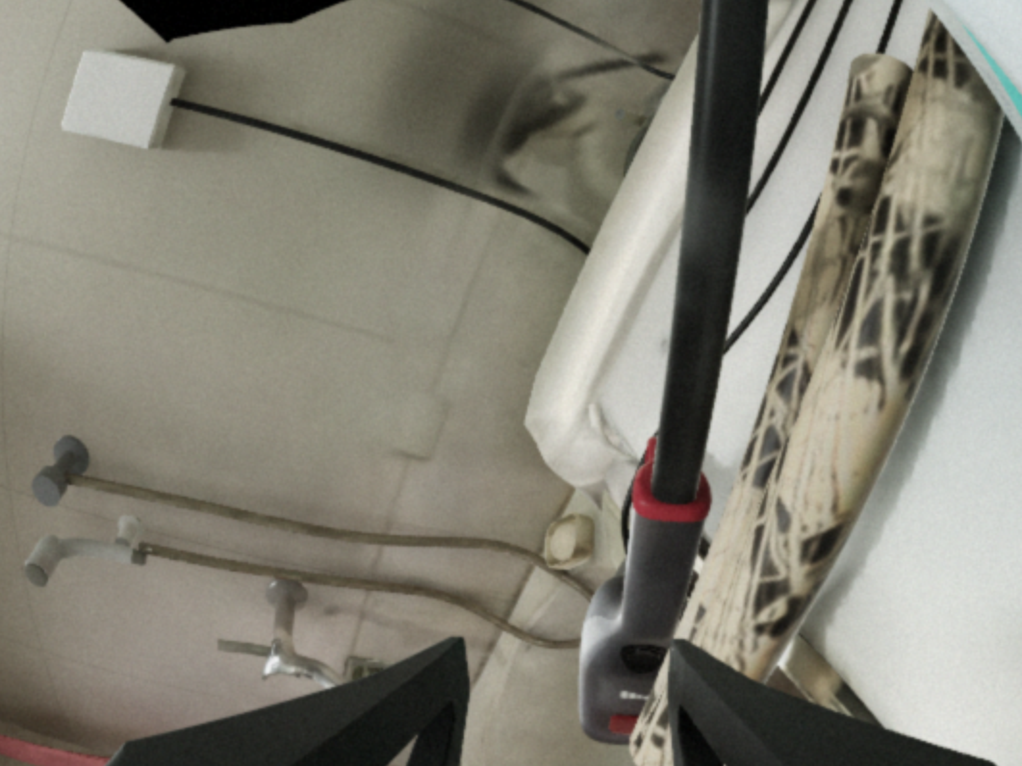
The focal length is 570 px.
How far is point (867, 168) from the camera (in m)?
0.223
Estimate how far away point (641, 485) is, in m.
0.292
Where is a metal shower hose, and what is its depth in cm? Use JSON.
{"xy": [532, 559], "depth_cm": 69.1}
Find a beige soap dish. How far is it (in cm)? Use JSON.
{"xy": [586, 551], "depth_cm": 65.0}
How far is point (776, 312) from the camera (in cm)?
30.3
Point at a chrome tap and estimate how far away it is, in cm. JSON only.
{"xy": [276, 595], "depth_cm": 64.3}
